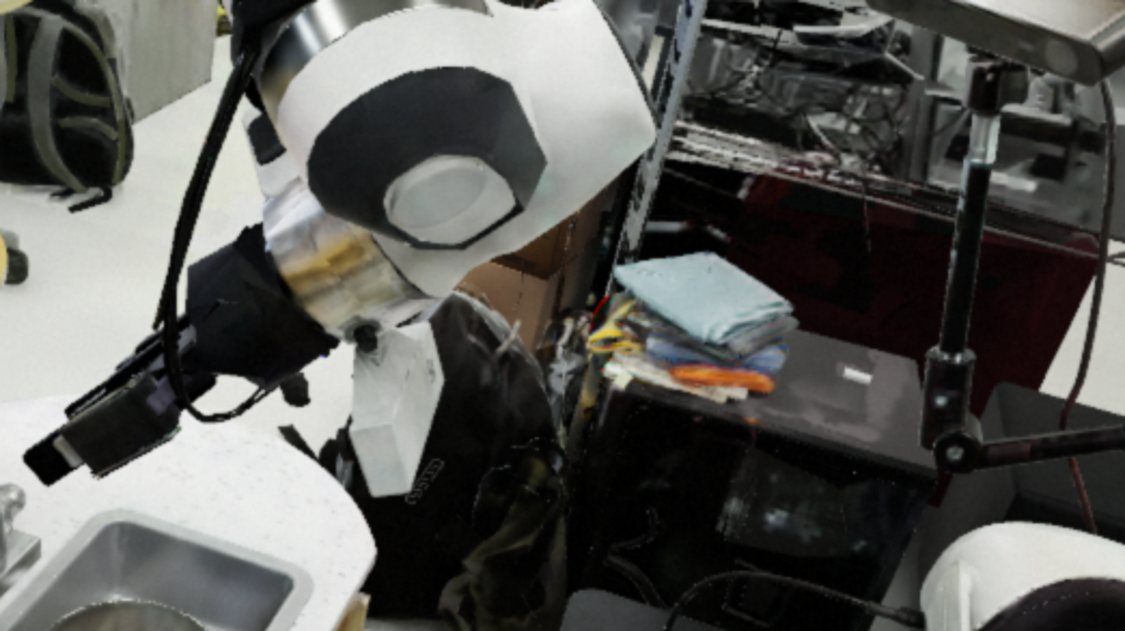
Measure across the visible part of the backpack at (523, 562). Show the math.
Real size ≈ 16.1 cm
Opposite edges: (446, 561), (566, 563)
Size in pixels = √((566 − 446)² + (563 − 561)²) = 120 px
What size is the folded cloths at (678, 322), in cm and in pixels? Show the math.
Real size ≈ 25.1 cm
Opposite edges: (594, 310), (784, 337)
Size in pixels = √((784 − 594)² + (337 − 310)²) = 192 px
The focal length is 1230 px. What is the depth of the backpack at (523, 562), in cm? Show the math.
Depth = focal length × real size / size in pixels = 1230 × 16.1 / 120 = 165.0 cm
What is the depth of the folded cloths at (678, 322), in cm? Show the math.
Depth = focal length × real size / size in pixels = 1230 × 25.1 / 192 = 160.8 cm
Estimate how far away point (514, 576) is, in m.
1.647
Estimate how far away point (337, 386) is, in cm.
231.2
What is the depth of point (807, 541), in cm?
164.4
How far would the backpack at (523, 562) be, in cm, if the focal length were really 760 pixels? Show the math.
Depth = focal length × real size / size in pixels = 760 × 16.1 / 120 = 102.0 cm
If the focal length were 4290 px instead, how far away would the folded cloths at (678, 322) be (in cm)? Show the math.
Depth = focal length × real size / size in pixels = 4290 × 25.1 / 192 = 560.8 cm
